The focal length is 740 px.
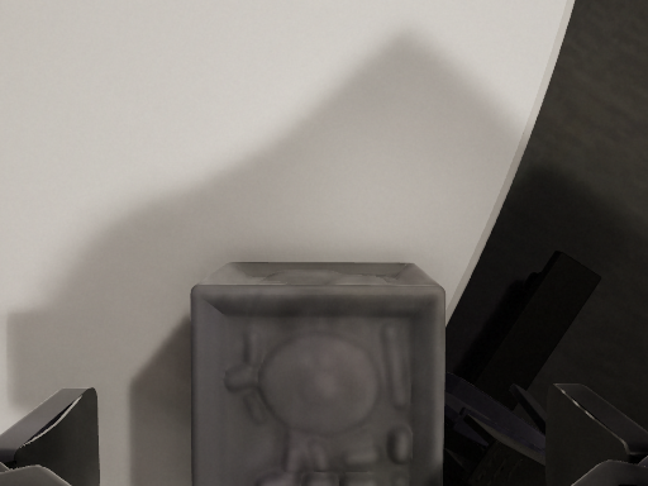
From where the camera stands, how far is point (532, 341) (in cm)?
85.1

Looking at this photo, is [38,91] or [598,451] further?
[38,91]

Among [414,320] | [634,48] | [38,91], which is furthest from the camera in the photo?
[634,48]

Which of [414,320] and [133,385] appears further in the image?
[133,385]

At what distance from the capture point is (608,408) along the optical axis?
0.12 m

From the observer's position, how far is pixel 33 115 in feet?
0.68

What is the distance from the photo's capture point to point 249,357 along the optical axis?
16.0 centimetres

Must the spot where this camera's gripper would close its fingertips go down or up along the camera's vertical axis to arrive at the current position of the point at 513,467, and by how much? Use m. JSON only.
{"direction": "down", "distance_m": 0.034}

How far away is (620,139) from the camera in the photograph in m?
0.95

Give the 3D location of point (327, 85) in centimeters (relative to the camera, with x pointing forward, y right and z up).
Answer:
(20.7, 0.1, 4.4)

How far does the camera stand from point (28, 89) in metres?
0.21

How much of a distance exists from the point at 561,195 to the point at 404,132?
2.625 feet

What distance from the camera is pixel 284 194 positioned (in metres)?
0.21

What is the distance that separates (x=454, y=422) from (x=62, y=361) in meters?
0.14

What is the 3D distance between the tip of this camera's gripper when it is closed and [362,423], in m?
0.01

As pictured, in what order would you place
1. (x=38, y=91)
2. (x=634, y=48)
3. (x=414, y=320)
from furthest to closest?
(x=634, y=48) > (x=38, y=91) > (x=414, y=320)

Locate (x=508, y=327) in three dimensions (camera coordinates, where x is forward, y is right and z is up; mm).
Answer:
(858, 214, -98)

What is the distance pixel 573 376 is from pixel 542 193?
0.24 meters

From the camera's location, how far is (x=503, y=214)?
0.96 metres

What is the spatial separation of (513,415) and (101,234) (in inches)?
6.83

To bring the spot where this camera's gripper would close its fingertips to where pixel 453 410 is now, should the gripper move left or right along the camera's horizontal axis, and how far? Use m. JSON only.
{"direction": "right", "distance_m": 0.047}

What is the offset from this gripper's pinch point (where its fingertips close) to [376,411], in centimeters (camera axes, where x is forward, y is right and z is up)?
(0.8, 1.2, 0.0)

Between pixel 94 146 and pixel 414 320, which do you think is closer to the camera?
pixel 414 320

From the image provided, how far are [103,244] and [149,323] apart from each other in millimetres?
26

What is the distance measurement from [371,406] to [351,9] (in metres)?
0.11

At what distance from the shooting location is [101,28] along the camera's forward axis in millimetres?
206

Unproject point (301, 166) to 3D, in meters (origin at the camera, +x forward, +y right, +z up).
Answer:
(0.209, -0.006, 0.022)
